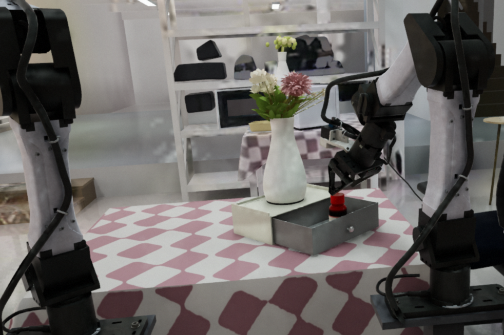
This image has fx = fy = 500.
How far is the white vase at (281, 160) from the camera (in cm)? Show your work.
Real size ≈ 20.5 cm
Opposite edges: (278, 118), (286, 204)
Size in the image = √((286 − 278)² + (204 − 118)²) = 86 px
Depth = focal length × real size ÷ size in the image = 500 × 20.5 ÷ 86 = 119.2 cm
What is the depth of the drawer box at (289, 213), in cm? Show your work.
Real size ≈ 31.3 cm
Opposite edges: (241, 201), (364, 232)
Size in the image = √((364 − 241)² + (232 − 201)²) = 127 px
Depth = focal length × real size ÷ size in the image = 500 × 31.3 ÷ 127 = 123.2 cm
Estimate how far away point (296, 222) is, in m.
1.198
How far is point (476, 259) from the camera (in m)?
0.782
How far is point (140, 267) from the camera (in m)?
1.052
